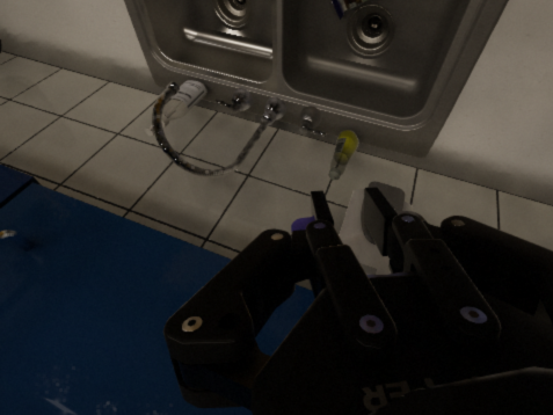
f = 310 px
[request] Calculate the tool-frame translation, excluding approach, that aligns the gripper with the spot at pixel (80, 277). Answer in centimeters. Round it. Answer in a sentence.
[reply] It's 18 cm to the left and 7 cm down in the gripper's frame.
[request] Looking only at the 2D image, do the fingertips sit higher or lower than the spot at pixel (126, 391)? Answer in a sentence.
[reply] The fingertips are higher in the 2D image.
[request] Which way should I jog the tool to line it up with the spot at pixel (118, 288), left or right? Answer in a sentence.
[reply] Horizontally, the spot at pixel (118, 288) is offset from the gripper to the left.
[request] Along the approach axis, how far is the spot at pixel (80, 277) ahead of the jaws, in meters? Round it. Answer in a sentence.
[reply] The forward distance from the fingertips along the gripper's pointing direction to the spot at pixel (80, 277) is 0.03 m.
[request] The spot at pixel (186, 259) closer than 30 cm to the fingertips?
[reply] Yes.
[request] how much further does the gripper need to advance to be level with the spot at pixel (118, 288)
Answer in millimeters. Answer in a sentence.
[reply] The remaining forward travel before the fingers are even with the spot at pixel (118, 288) is 26 mm.
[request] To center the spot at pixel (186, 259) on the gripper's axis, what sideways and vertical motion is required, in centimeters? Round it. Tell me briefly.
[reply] It's 11 cm to the left and 6 cm down.
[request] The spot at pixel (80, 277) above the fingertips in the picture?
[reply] No.
